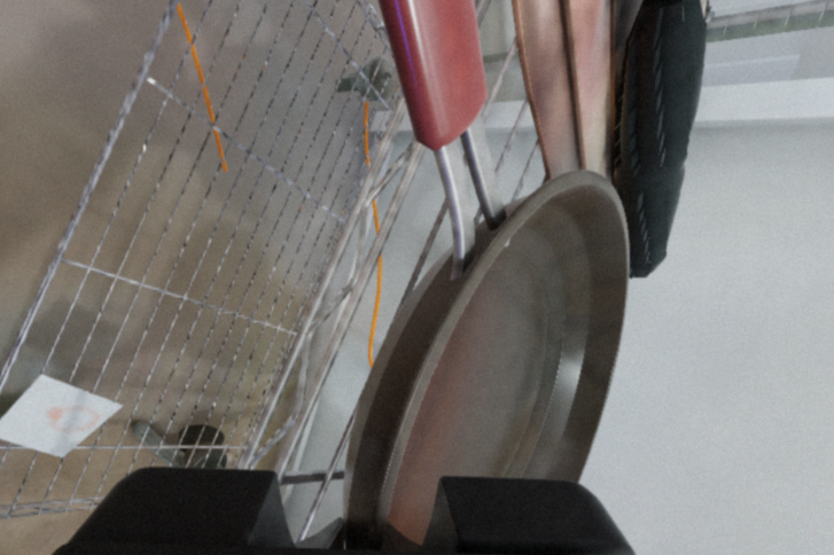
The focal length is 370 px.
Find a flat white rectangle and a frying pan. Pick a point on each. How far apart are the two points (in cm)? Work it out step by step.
Flat white rectangle: at (43, 415), depth ≈ 46.3 cm
Frying pan: at (515, 370), depth ≈ 24.6 cm
Difference in the image plane ≈ 50.9 cm
Depth difference = 46.3 - 24.6 = 21.7 cm
Total distance = √(difference in the image plane² + depth difference²) = √(50.9² + 21.7²) = 55.3 cm
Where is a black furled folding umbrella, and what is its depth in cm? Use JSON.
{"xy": [665, 117], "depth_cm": 23.6}
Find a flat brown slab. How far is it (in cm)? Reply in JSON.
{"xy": [592, 45], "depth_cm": 21.0}
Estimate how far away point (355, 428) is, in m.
0.135
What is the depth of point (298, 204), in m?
0.921
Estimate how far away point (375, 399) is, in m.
0.121
